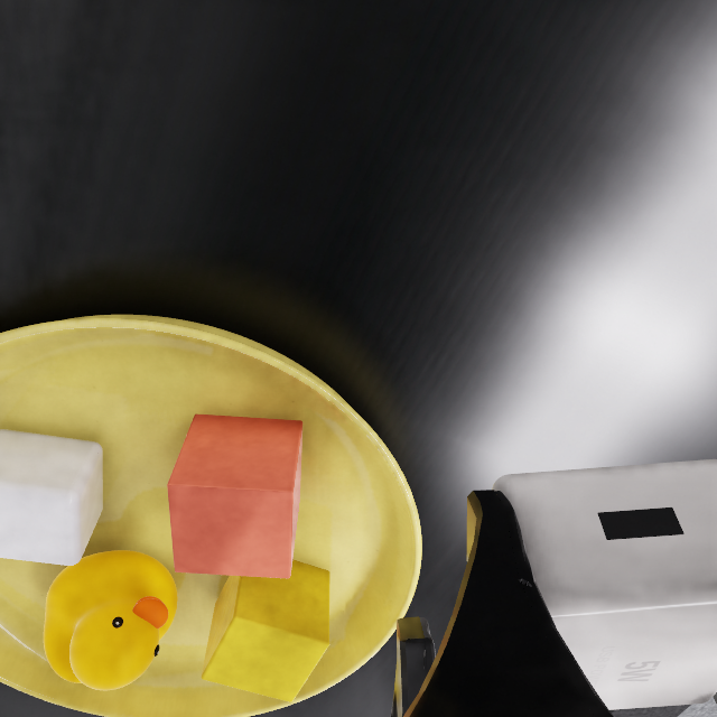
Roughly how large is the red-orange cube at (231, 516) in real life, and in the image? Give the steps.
True span ≈ 4.9 cm
Opposite edges: (229, 575), (237, 416)
Span in the image = √((237 - 229)² + (575 - 416)²) = 159 px
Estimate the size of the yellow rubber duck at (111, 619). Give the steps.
True span ≈ 4.4 cm
Opposite edges: (46, 599), (163, 635)
Span in the image = √((163 - 46)² + (635 - 599)²) = 122 px
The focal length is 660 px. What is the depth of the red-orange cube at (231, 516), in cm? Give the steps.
Depth = focal length × true span / span in the image = 660 × 4.9 / 159 = 20.3 cm
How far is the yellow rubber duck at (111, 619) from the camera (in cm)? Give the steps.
Depth = focal length × true span / span in the image = 660 × 4.4 / 122 = 23.8 cm
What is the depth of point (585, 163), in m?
0.184
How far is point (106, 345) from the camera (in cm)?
20.3
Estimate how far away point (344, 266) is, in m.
0.198
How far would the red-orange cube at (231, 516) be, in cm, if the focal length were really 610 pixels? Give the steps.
Depth = focal length × true span / span in the image = 610 × 4.9 / 159 = 18.8 cm
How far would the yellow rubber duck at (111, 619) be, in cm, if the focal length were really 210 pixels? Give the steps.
Depth = focal length × true span / span in the image = 210 × 4.4 / 122 = 7.6 cm
